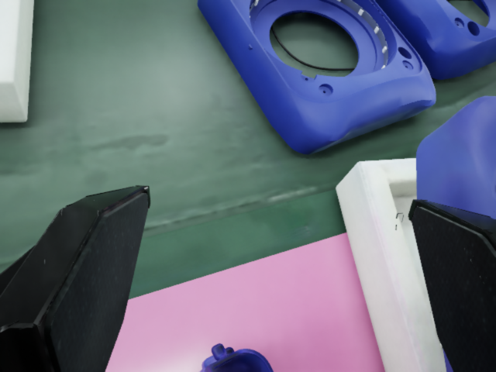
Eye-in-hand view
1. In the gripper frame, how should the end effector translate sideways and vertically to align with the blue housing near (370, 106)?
3.6 inches right, 3.0 inches down
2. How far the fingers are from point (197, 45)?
About 14.1 inches
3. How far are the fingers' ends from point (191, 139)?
About 11.0 inches
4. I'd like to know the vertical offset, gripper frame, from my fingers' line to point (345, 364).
8.0 inches down
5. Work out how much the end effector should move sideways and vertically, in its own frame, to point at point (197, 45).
2.6 inches left, 1.8 inches down
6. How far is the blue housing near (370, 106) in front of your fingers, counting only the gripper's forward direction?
About 10.3 inches
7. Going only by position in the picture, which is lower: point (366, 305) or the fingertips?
Point (366, 305)
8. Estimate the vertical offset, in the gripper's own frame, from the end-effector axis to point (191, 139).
4.0 inches down
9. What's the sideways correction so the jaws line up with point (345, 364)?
2.3 inches right
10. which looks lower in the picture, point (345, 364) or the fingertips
Point (345, 364)
